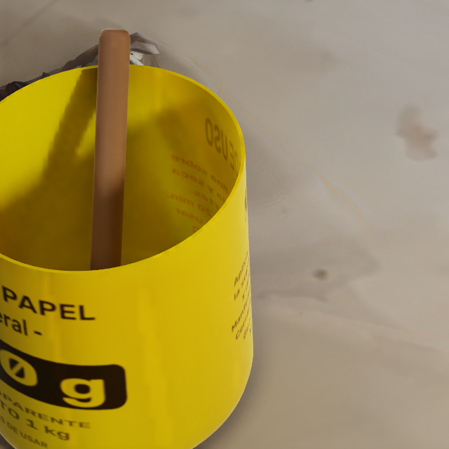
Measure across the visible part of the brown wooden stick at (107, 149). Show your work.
Actual span ~ 1.1 cm
Edges: (94, 149), (125, 150)
Span in pixels = sqrt((125 - 94)**2 + (150 - 149)**2) = 31 px
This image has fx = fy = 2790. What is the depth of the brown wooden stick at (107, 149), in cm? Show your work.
Distance from the camera = focal length * actual span / span in pixels = 2790 * 1.1 / 31 = 99.0 cm
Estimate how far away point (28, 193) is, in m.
1.020
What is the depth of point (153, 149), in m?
1.021
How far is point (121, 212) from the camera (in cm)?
99.3
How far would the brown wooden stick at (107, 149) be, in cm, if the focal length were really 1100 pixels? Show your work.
Distance from the camera = focal length * actual span / span in pixels = 1100 * 1.1 / 31 = 39.0 cm
